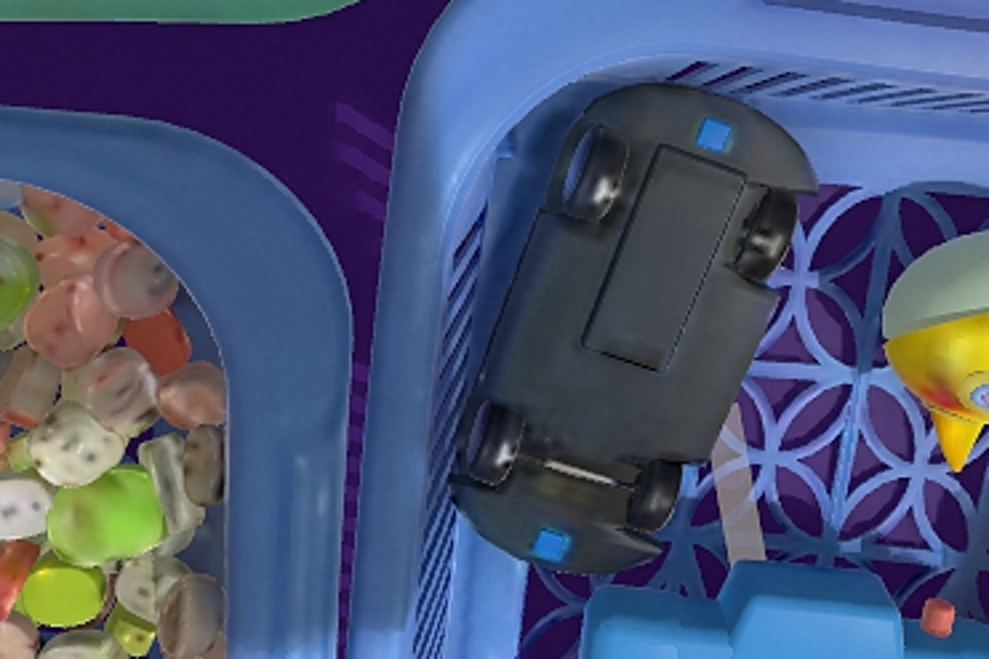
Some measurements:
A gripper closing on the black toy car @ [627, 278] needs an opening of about 3.3 cm.
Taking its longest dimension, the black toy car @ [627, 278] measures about 6.7 cm.
